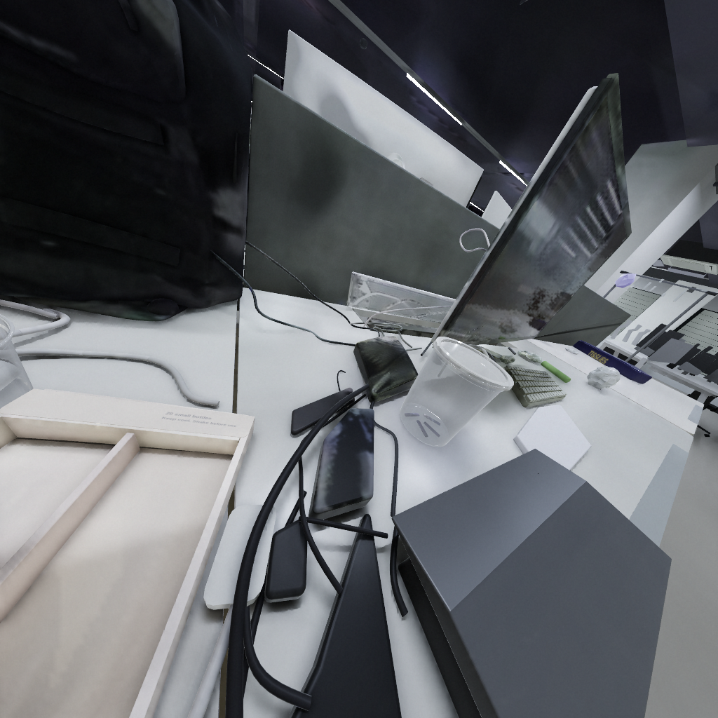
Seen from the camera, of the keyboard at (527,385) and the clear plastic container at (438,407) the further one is the keyboard.
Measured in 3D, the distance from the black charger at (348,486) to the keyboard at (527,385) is 63cm.
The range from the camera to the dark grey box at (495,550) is 18cm.
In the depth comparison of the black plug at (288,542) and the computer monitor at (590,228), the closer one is the black plug.
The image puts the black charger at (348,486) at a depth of 21cm.
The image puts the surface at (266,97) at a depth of 42cm.
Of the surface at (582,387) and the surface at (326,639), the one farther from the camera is the surface at (582,387).
